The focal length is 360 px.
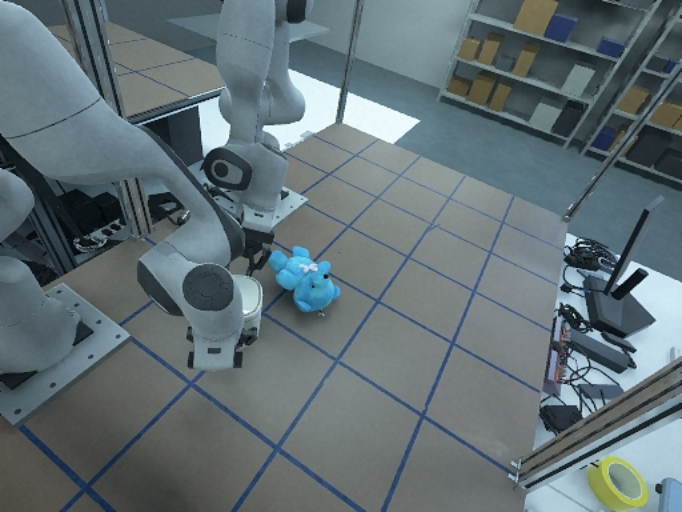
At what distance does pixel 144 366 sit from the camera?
82.5cm

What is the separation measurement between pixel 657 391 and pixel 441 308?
60.8 centimetres

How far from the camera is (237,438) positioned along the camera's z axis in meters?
0.752

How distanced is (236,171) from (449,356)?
2.362 feet

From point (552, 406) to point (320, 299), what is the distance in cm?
69.5

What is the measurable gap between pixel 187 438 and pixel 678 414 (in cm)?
82.0

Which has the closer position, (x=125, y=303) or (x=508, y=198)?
(x=125, y=303)

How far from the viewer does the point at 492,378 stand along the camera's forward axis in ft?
3.152

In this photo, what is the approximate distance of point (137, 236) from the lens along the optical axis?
1.076 metres

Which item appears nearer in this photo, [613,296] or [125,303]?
[125,303]

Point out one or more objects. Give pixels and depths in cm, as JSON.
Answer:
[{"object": "tape roll", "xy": [605, 487], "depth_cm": 84.4}, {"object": "black flat box", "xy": [625, 316], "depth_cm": 127.7}, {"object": "blue plush bear", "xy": [299, 274], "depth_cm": 99.0}]

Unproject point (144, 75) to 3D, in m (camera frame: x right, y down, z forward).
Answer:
(-1.039, -0.955, 1.924)

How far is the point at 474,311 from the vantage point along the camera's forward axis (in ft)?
3.677

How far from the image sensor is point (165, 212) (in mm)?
2138

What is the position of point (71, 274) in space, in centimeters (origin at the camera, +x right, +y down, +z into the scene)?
(-71.6, 4.8, 96.6)

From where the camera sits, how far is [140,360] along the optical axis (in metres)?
0.832

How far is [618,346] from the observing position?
1226 mm

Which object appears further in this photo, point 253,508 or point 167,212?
point 167,212
